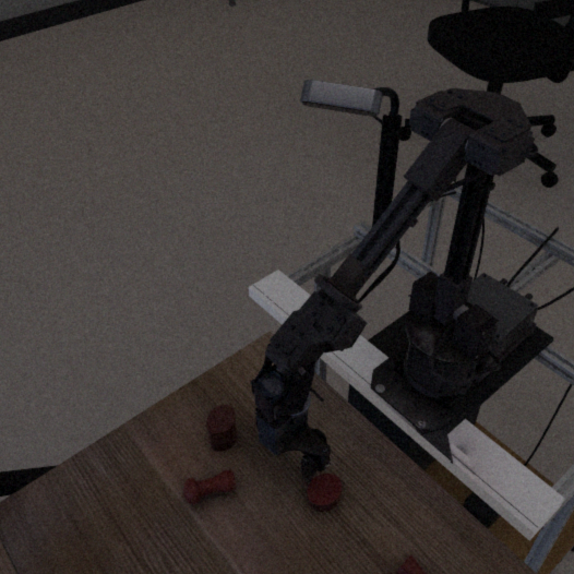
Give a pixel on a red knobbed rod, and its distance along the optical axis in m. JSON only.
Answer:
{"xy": [225, 486], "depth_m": 0.723}

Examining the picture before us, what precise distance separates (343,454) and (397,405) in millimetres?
102

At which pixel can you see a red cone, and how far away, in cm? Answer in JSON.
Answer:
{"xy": [411, 565], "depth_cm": 65.8}

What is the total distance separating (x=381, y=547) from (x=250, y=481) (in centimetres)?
15.9

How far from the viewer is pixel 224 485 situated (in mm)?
723

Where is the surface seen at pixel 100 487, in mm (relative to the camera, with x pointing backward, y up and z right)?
(-745, -228, -213)

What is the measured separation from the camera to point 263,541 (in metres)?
0.699

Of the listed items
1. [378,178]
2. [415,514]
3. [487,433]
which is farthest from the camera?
[487,433]

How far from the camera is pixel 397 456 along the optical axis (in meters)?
0.768

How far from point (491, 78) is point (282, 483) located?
1.717 m

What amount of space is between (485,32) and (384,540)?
78.69 inches

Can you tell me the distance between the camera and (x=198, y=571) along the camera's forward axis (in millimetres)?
679

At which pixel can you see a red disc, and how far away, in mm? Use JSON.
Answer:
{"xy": [319, 489], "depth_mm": 723}

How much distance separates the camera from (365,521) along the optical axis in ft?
2.343

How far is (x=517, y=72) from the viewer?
202.1cm

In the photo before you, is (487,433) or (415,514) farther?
(487,433)

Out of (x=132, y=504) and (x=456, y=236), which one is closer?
(x=456, y=236)

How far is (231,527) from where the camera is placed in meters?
0.710

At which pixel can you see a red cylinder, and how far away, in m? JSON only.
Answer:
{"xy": [219, 434], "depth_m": 0.751}

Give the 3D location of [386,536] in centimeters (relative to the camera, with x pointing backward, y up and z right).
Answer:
(-70.2, -26.5, 10.6)

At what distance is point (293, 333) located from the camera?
1.919 ft
